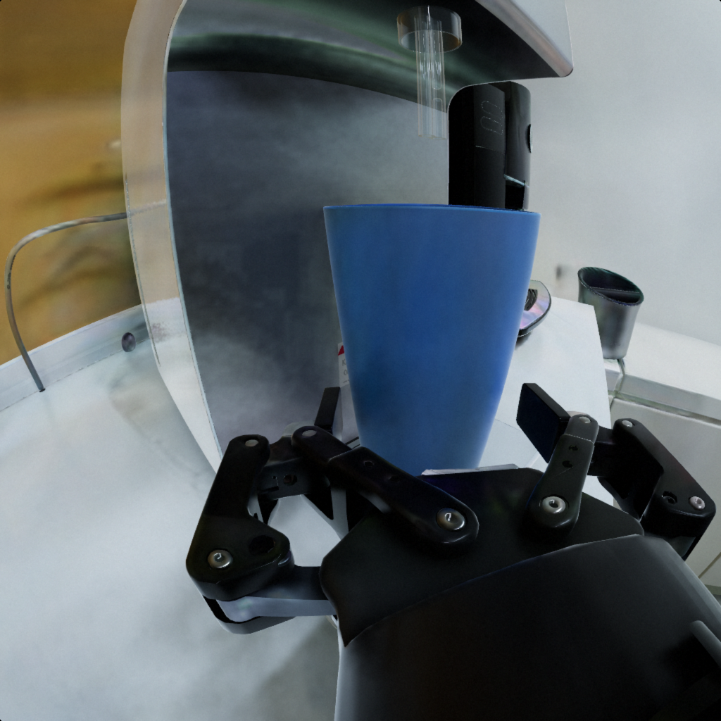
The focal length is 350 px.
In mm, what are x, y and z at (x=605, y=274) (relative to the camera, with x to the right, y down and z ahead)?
(602, -211, 701)

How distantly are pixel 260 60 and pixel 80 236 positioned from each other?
1.411 feet

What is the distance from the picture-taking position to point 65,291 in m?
0.360

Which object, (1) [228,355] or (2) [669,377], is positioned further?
(2) [669,377]

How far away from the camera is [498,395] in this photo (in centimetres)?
13.8

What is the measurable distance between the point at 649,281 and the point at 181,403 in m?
1.209

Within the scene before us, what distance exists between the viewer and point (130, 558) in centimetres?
15.6

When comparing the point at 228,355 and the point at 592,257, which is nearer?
the point at 228,355

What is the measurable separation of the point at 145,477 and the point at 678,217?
4.286ft

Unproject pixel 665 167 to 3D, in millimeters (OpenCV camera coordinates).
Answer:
(897, -567, 642)

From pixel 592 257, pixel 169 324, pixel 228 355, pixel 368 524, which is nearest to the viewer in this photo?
pixel 368 524

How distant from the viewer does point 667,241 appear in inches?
28.61

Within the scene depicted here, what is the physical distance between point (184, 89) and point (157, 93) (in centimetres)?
1.6

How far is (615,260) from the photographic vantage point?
2.800 feet

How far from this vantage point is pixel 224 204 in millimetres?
128

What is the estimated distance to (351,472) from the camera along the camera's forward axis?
0.282ft

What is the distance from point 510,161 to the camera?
0.343m
